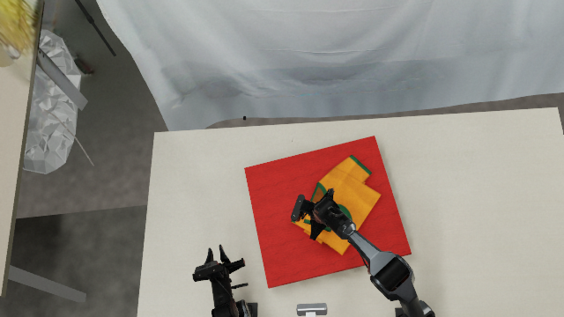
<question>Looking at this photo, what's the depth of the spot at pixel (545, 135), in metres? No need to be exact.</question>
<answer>~2.0 metres.</answer>
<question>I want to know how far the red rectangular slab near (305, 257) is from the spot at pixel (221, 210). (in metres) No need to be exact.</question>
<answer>~0.4 metres.</answer>
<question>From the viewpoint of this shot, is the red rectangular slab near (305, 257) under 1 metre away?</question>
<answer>No.</answer>
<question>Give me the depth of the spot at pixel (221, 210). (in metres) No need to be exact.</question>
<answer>~2.0 metres.</answer>
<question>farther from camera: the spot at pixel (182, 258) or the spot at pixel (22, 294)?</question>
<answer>The spot at pixel (22, 294).</answer>
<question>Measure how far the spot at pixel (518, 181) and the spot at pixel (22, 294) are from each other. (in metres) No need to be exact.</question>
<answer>~2.3 metres.</answer>
